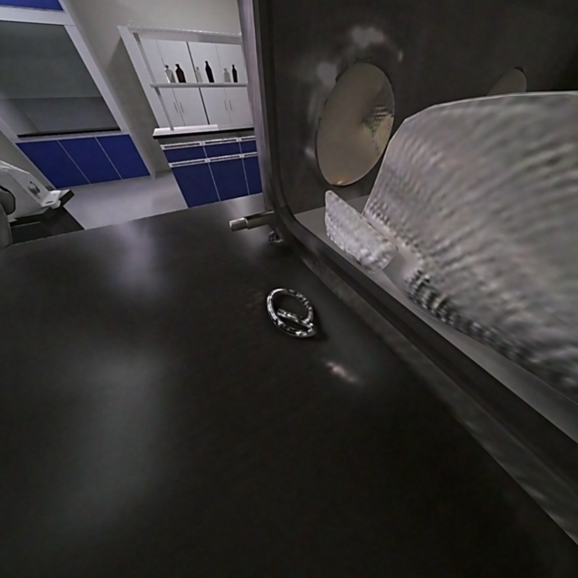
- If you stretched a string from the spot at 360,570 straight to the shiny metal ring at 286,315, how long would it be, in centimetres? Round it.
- 14cm
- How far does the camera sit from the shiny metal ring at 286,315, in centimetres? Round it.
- 16cm
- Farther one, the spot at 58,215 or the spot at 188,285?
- The spot at 58,215
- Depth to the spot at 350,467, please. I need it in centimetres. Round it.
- 10cm
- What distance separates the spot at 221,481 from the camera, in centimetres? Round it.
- 10cm
